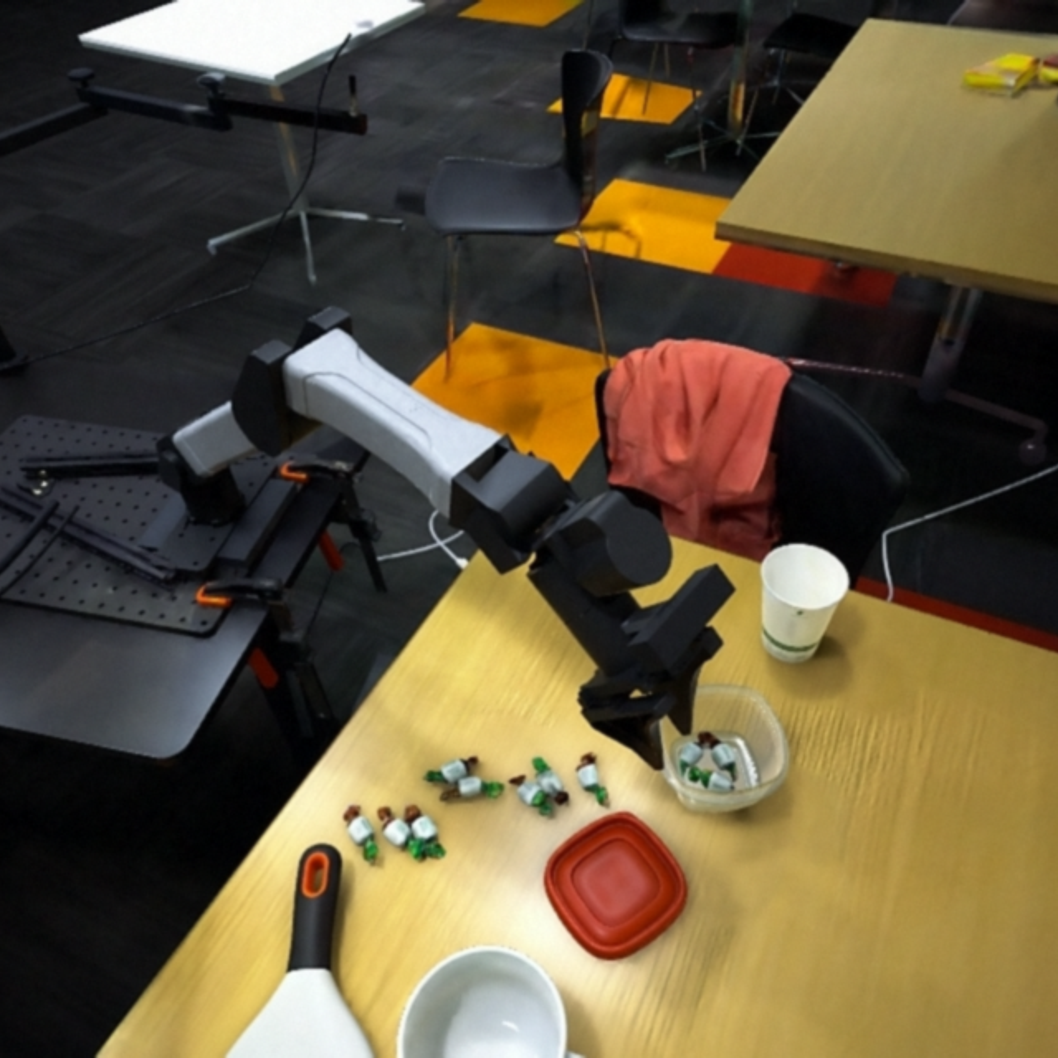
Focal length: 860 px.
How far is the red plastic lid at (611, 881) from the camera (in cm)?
74.8
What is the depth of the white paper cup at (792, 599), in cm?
95.8
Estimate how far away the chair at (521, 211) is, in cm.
240.1
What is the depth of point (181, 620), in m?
0.967
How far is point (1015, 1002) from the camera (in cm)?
70.0
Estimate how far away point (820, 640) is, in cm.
96.6
